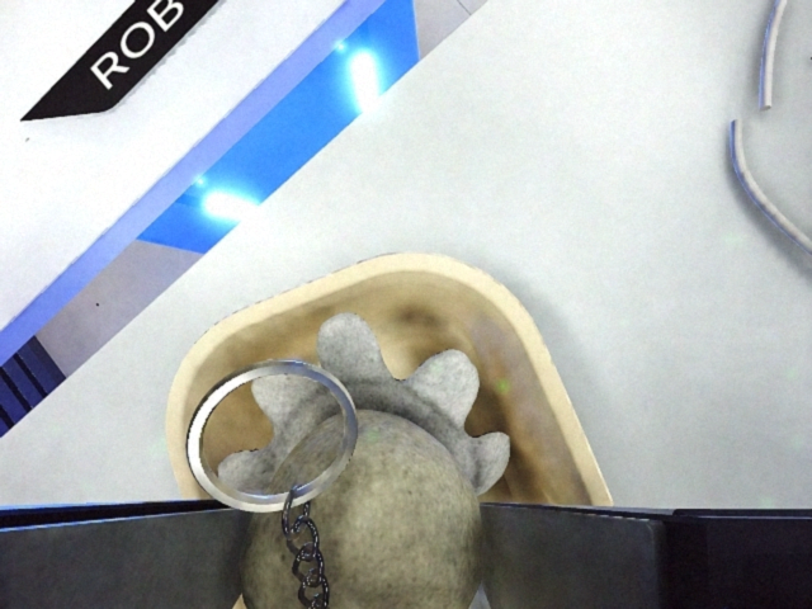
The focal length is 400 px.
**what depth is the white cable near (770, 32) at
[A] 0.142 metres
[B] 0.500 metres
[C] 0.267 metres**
A

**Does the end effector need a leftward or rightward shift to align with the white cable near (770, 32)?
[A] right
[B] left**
A

